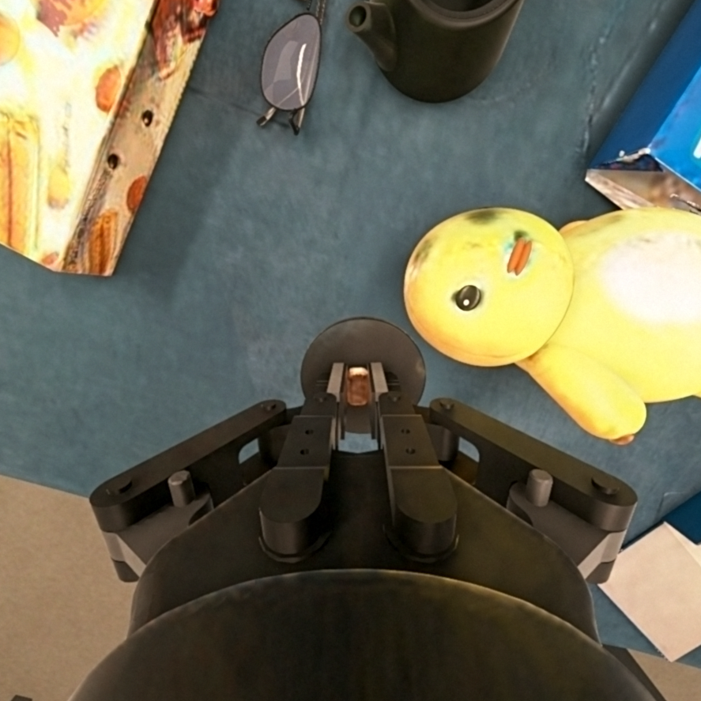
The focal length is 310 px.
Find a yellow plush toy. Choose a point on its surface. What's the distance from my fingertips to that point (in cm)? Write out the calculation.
Where the fingertips would meet: at (357, 386), depth ≈ 15.7 cm
Yellow plush toy: at (561, 311), depth ≈ 16.6 cm
Ahead = object depth - fingertip depth = 16.6 - 15.7 = 0.9 cm
Right of the fingertips ≈ 10.8 cm
Down from the fingertips ≈ -3.8 cm
Total distance = sqrt(ahead^2 + right^2 + down^2) = sqrt(0.9^2 + 10.8^2 + (-3.8)^2) = 11.5 cm
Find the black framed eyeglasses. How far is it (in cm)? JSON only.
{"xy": [279, 88], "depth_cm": 21.3}
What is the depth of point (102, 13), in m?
0.172
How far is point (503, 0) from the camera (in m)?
0.169
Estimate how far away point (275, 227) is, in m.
0.243
